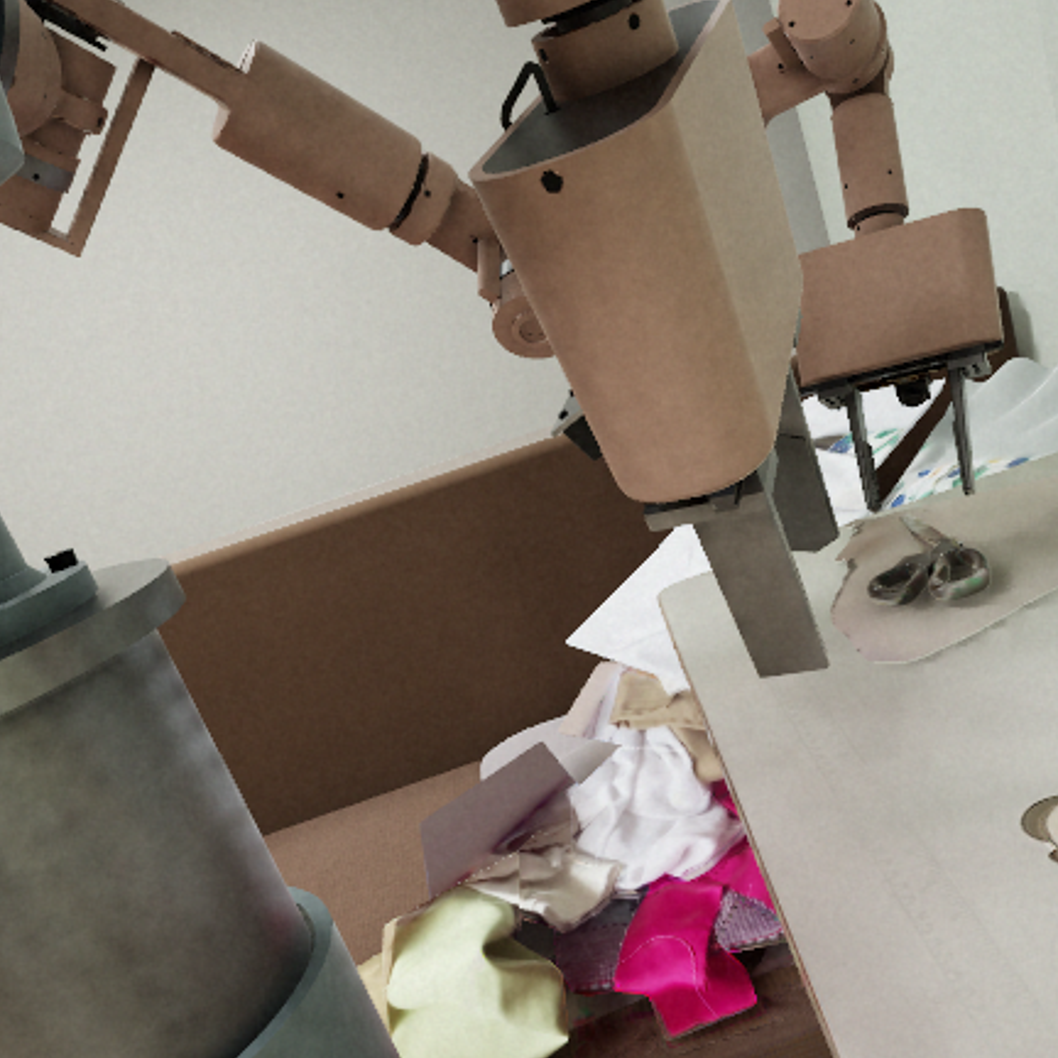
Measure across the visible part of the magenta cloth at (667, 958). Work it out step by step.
True span ≈ 10.9 cm
Opposite edges: (614, 969), (724, 948)
Apparent span = √((724 - 614)² + (969 - 948)²) = 112 px
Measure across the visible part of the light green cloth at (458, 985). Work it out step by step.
True span ≈ 16.1 cm
Opposite edges: (387, 1012), (543, 955)
Apparent span = √((543 - 387)² + (1012 - 955)²) = 166 px
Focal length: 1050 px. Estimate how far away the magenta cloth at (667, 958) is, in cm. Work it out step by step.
Depth = focal length · true span / apparent span = 1050 · 10.9 / 112 = 102.2 cm
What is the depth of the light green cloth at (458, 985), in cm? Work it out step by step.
Depth = focal length · true span / apparent span = 1050 · 16.1 / 166 = 101.8 cm
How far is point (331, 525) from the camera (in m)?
1.628
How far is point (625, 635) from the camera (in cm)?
129.4
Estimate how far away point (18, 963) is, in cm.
31.9
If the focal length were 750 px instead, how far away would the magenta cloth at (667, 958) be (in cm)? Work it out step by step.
Depth = focal length · true span / apparent span = 750 · 10.9 / 112 = 73.0 cm
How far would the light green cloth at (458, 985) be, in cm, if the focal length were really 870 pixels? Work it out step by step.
Depth = focal length · true span / apparent span = 870 · 16.1 / 166 = 84.4 cm
